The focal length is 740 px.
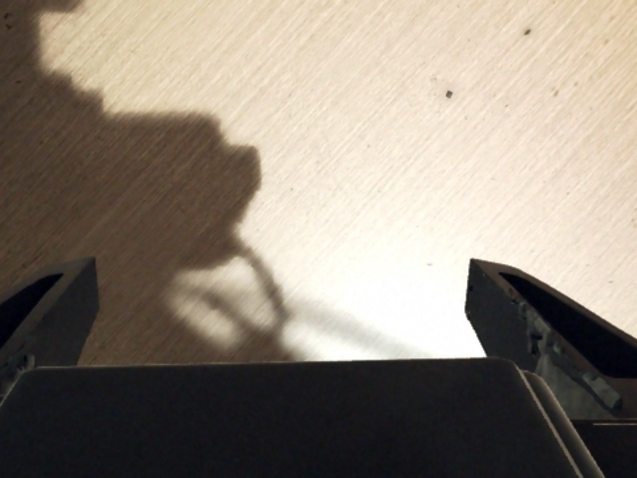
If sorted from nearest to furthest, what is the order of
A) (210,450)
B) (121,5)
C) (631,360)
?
(210,450) → (631,360) → (121,5)

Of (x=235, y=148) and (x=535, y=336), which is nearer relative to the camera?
(x=535, y=336)

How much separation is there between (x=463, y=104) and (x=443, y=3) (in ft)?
0.13

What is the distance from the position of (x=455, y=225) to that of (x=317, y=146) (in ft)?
0.20

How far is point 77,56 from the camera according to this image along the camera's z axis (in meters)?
0.28

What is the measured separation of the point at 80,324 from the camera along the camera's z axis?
12.5 cm

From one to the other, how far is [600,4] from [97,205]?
21.3cm

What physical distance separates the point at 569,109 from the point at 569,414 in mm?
233

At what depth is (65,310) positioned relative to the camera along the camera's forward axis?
115 mm

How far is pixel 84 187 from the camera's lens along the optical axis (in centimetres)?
27.9

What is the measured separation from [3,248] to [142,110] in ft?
0.24

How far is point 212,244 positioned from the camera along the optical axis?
0.934 ft

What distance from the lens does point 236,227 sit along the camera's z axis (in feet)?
0.94

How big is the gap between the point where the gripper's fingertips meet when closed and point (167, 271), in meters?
0.15

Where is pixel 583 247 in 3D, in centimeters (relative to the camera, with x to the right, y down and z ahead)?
(10.5, 0.3, 30.0)

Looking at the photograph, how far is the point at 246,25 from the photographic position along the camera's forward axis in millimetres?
286

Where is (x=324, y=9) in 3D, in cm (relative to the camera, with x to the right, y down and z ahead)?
(0.2, -8.9, 28.9)

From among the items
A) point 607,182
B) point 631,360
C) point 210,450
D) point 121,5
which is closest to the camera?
point 210,450

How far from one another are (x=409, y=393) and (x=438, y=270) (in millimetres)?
267

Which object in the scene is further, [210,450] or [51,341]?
[51,341]

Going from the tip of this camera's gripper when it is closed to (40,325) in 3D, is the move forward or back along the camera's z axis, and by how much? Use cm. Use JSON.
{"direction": "back", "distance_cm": 3.6}

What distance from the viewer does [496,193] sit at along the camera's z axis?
29.7cm

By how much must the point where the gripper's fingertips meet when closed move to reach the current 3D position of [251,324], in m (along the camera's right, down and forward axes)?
(-0.019, 0.024, 0.149)

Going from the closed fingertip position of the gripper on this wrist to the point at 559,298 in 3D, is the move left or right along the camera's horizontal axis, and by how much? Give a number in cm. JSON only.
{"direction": "right", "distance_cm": 4.4}

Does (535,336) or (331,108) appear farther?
(331,108)

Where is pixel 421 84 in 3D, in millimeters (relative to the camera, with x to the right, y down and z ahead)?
(40, -61, 293)

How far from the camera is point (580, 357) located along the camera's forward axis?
0.305ft
